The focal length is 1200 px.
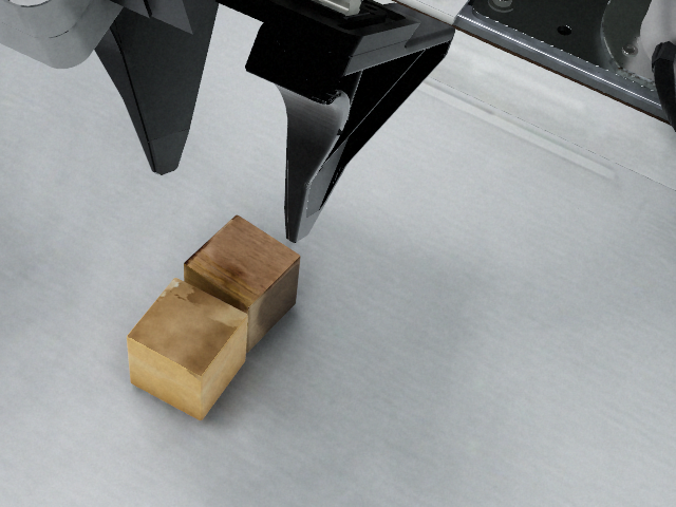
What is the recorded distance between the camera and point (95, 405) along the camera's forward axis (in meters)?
0.405

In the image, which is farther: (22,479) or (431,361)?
(431,361)

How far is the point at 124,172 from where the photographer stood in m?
0.469

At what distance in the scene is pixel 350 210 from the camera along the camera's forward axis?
0.467m

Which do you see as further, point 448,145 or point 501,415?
point 448,145

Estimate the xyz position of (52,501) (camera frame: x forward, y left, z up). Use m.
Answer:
(0.382, 0.091, -0.079)

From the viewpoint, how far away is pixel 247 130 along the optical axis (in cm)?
48.9

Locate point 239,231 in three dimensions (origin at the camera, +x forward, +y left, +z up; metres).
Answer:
(0.418, 0.034, 0.008)

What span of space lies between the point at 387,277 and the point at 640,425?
105 millimetres

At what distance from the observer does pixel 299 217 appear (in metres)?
0.356

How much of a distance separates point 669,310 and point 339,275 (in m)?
0.124

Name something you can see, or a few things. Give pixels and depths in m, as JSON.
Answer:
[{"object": "wood cube", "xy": [182, 335], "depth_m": 0.390}]

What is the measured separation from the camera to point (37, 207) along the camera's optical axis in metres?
0.455

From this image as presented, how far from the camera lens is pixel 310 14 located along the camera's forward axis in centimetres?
26.3

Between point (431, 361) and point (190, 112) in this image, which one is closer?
point (190, 112)

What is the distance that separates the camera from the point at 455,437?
410 mm

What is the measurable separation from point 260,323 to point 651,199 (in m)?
0.174

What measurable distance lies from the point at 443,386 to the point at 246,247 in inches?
3.31
